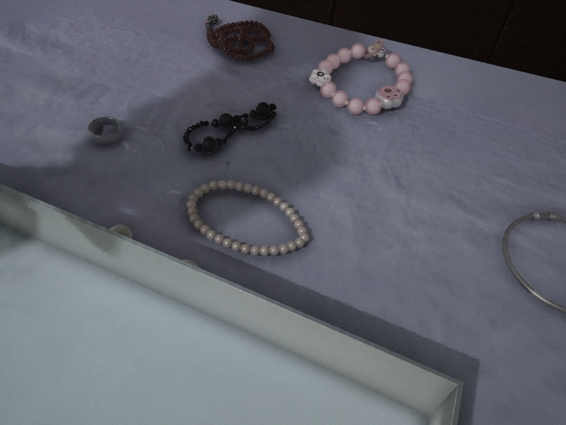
Operator: Find the depth of the dark red bead necklace at [229, 47]. Report lengths in centimeters. Format: JSON
Robot: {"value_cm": 40.5}
Operator: How much farther from the camera is the pink bead charm bracelet at [384, 100] than the thin metal bangle at [550, 218]? Report lengths in centimeters. Format: JSON
Robot: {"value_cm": 5.6}
Operator: The ring at [112, 139] and the black bead bracelet at [206, 145]: distance? Report lengths in centimeters. Format: JSON
Robot: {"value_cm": 6.4}
Operator: What is the direct line distance between the pink bead charm bracelet at [384, 100] and the small bead bracelet at [241, 186]? Report lengths in centimeters. Format: JSON
Robot: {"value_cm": 13.8}
